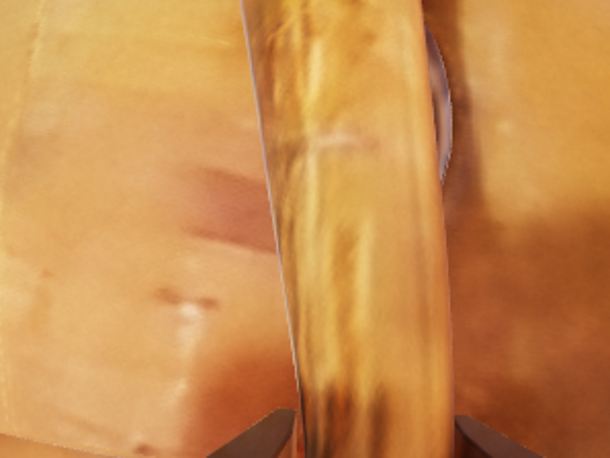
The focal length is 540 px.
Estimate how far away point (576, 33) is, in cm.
17.6
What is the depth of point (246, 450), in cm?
8.0
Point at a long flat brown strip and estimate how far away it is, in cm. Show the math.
Pixel: (359, 133)
Edges: (282, 288), (448, 276)
Span in pixels = √((448 - 282)² + (288 - 276)²) = 166 px
True span ≈ 3.1 cm
Distance = focal length · true span / span in pixels = 540 · 3.1 / 166 = 10.1 cm
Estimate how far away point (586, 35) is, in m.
0.175
